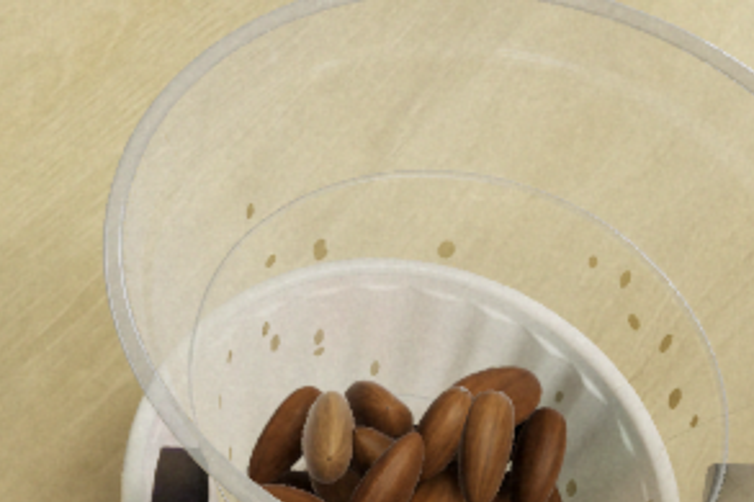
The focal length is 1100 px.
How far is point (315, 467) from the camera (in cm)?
19.6
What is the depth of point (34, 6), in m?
0.416
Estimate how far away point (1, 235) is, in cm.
35.7
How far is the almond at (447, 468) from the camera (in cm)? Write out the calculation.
True size ≈ 1.9 cm
Opposite edges: (399, 439), (493, 496)
Size in pixels = √((493 − 399)² + (496 − 439)²) = 110 px
Depth = focal length × true size / size in pixels = 1100 × 1.9 / 110 = 19.0 cm
